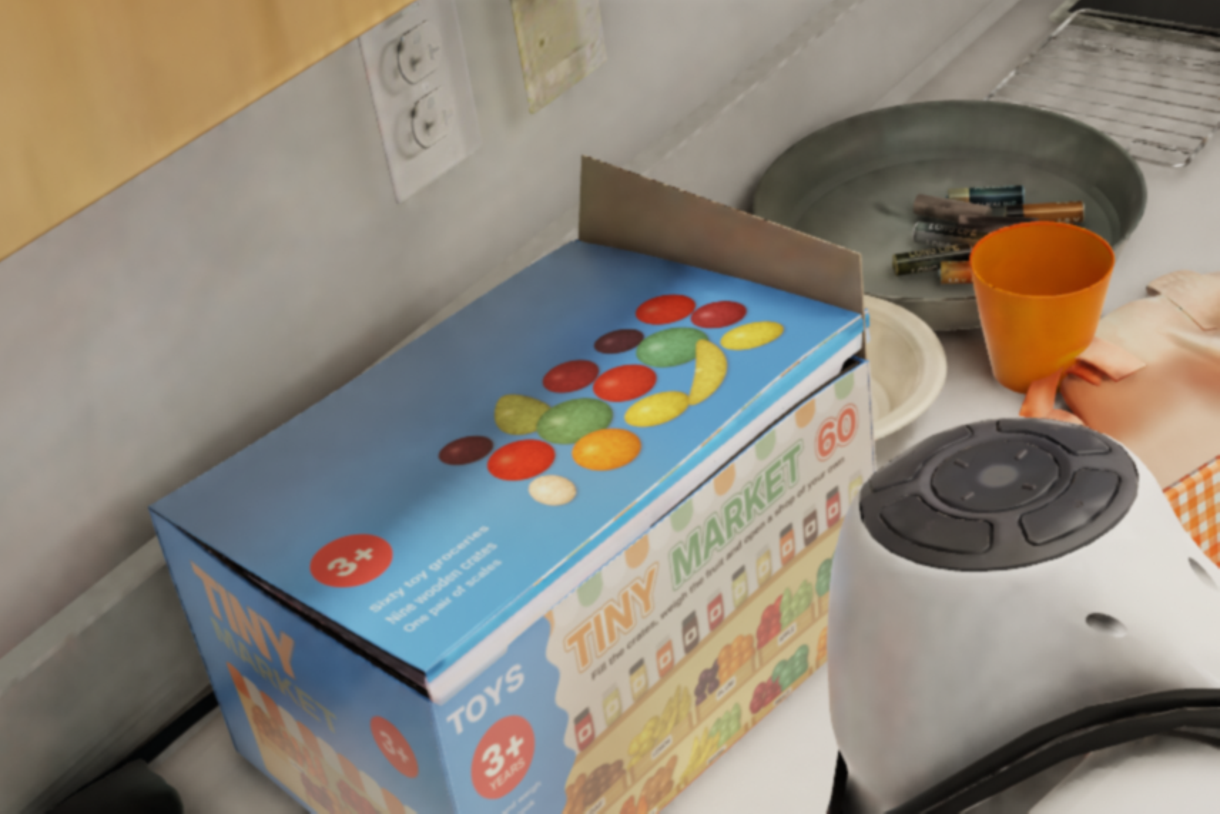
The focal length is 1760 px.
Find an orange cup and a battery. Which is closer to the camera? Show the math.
Orange cup: pixel (1038, 327), depth ≈ 98.7 cm
Battery: pixel (949, 214), depth ≈ 117.5 cm
Compare the depths: 98.7 < 117.5
Closer to the camera: orange cup
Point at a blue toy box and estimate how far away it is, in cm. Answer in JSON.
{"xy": [443, 570], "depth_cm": 72.1}
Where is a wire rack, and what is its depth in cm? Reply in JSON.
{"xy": [1083, 10], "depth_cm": 138.2}
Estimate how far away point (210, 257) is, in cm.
86.5
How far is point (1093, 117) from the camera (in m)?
1.250
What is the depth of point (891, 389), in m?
1.040
